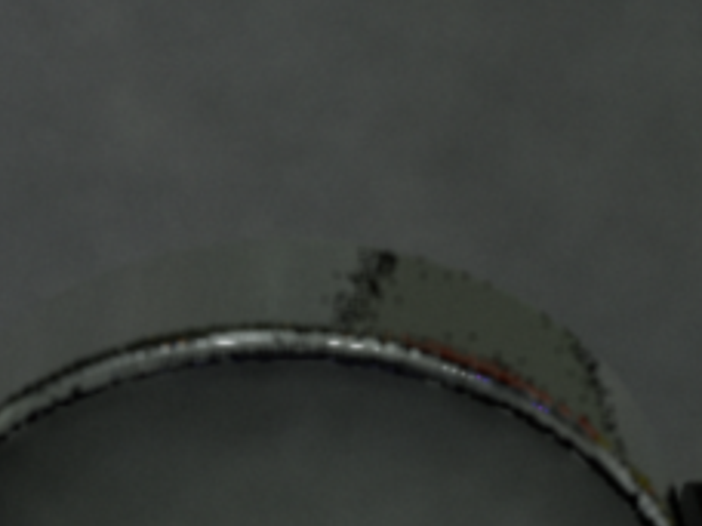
Distance of the surface at x=81, y=59 relative to the surface at x=666, y=96?
=> Approximately 8.3 cm.
Is the surface at x=81, y=59 or the surface at x=244, y=309 the nearer one?
=> The surface at x=244, y=309 is closer to the camera.
Less than 13 cm from the camera: is that where the surface at x=666, y=96 is?
=> Nope
